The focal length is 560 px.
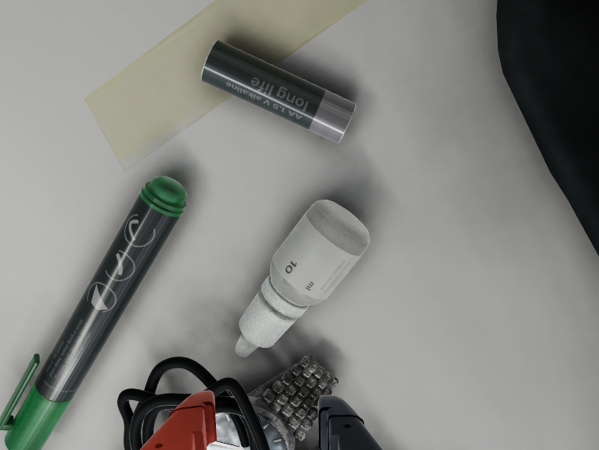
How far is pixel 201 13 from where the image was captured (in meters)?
0.180

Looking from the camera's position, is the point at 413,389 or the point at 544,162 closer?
the point at 544,162

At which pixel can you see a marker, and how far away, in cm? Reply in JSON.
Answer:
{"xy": [72, 345], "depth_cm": 20.2}

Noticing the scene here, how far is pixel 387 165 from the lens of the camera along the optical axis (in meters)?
0.191

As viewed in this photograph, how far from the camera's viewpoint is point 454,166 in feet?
0.623

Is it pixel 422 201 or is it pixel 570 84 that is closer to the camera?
pixel 570 84

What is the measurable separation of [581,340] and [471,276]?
48 mm

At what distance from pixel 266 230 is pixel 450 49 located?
0.086 metres

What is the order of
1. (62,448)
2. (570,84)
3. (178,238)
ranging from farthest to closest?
1. (62,448)
2. (178,238)
3. (570,84)

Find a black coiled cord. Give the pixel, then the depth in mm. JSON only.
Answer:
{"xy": [148, 397], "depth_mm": 201}

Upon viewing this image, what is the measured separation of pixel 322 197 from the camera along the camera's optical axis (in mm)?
196

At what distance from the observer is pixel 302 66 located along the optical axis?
183mm

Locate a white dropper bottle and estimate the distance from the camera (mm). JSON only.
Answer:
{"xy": [319, 267], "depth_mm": 179}

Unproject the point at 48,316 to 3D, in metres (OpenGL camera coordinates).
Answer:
(-0.097, -0.035, -0.218)

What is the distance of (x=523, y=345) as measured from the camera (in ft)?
0.685

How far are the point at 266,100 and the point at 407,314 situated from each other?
9.4cm

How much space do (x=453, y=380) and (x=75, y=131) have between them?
166 millimetres

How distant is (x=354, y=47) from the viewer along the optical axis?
0.591ft

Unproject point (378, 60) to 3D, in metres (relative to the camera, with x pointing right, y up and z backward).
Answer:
(0.025, 0.053, -0.181)

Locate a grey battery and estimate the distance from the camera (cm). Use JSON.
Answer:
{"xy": [226, 73], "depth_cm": 17.2}

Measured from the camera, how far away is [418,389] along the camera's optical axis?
0.713 feet
